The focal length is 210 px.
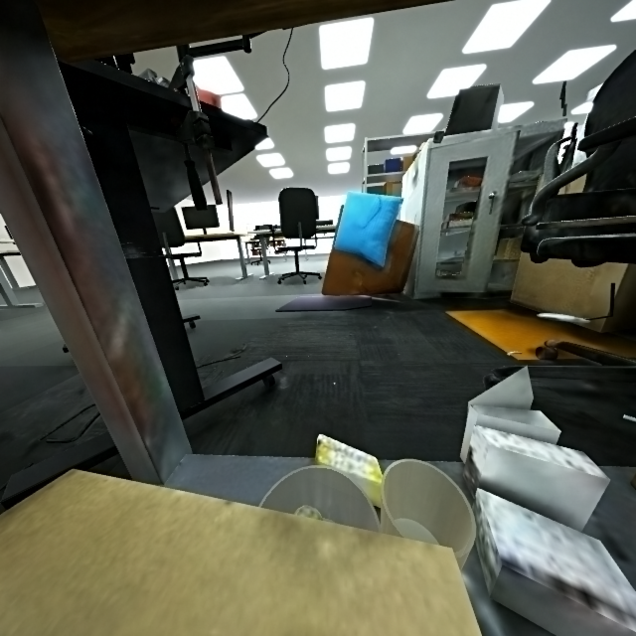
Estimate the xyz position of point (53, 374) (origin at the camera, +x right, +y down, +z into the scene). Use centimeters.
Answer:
(-119.8, 25.4, 95.9)

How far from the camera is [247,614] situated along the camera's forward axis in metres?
0.127

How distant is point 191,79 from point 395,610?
0.708m

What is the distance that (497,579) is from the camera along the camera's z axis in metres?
0.191

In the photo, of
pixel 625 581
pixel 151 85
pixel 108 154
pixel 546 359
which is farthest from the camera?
pixel 546 359

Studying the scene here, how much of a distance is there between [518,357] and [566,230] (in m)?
0.498

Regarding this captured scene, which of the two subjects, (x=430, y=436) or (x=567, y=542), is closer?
(x=567, y=542)

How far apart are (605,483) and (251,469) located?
1.346 ft

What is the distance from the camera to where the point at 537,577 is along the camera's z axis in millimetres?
175

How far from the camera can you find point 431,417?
1.957 feet

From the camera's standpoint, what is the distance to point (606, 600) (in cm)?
16.2

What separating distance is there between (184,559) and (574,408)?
0.933m

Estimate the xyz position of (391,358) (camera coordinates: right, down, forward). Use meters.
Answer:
(0.314, 0.173, 0.910)

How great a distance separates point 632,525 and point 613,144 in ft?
2.015

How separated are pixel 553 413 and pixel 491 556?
0.616m

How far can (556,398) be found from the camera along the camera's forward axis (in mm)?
634

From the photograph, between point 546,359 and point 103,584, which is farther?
point 546,359

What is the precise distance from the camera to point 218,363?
3.153ft

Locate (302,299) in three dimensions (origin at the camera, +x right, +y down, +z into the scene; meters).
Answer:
(-0.141, -0.169, 1.947)

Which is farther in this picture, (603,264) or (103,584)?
(603,264)

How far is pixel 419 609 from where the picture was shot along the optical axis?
12.5cm

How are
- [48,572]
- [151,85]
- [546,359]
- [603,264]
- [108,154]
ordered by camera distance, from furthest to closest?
[603,264], [546,359], [108,154], [151,85], [48,572]

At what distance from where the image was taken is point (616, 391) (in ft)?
2.133
